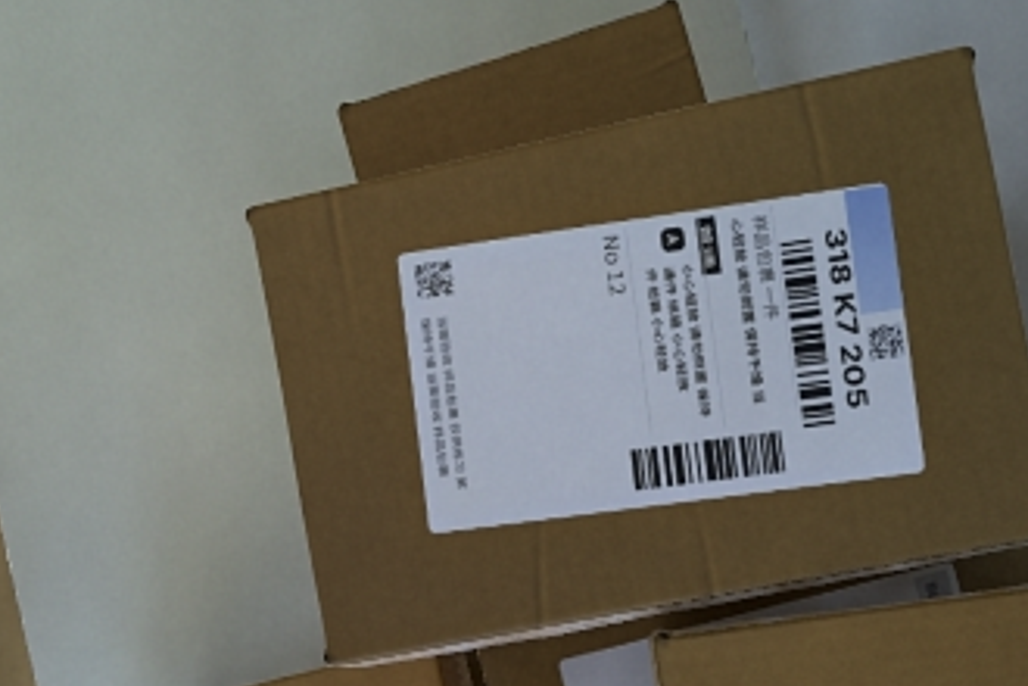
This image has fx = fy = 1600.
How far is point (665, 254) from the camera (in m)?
0.423
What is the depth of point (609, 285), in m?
0.425
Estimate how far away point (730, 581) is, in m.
0.418
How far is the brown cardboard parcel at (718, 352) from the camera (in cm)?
41.8
